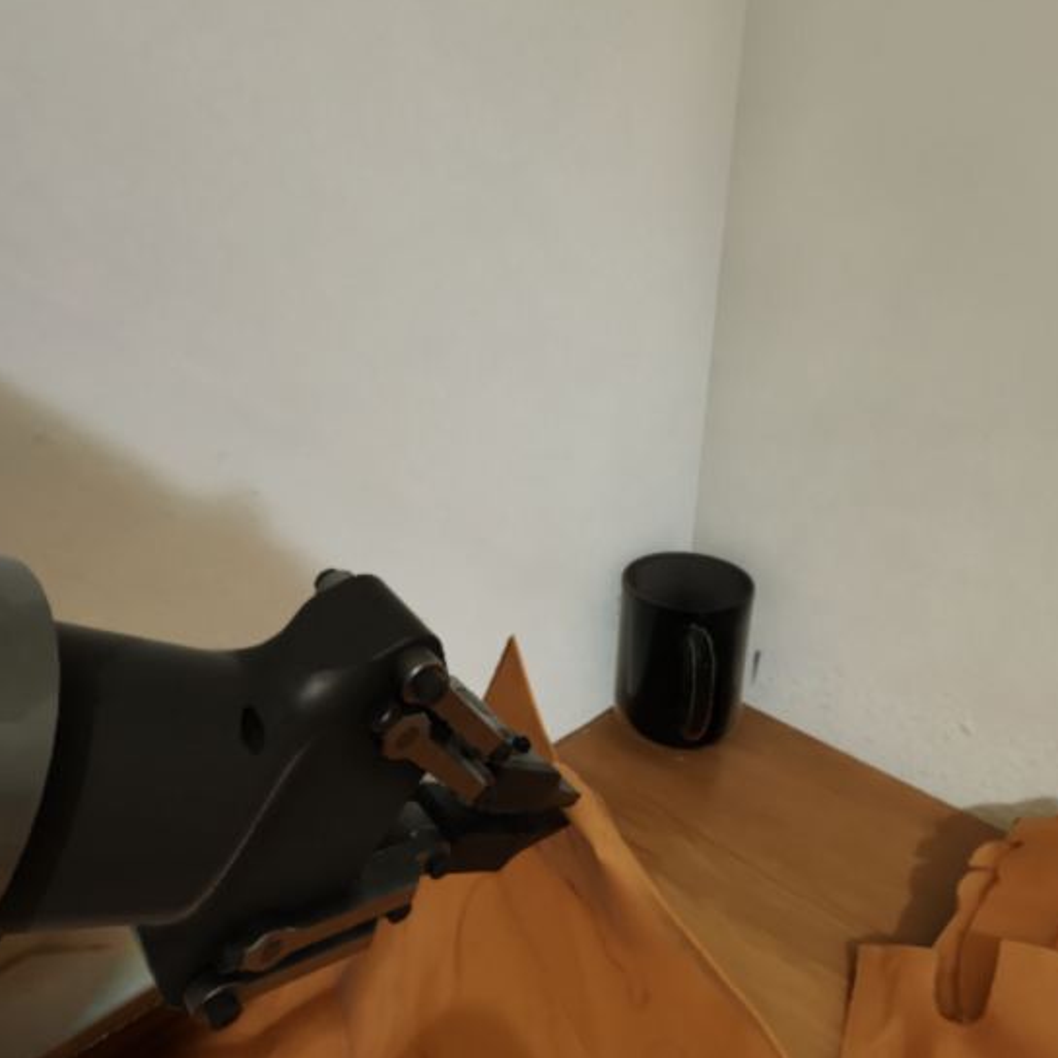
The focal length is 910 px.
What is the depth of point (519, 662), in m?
0.347
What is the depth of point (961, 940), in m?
0.423
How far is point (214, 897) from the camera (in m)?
0.176
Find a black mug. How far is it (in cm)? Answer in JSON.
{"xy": [674, 624], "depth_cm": 53.9}
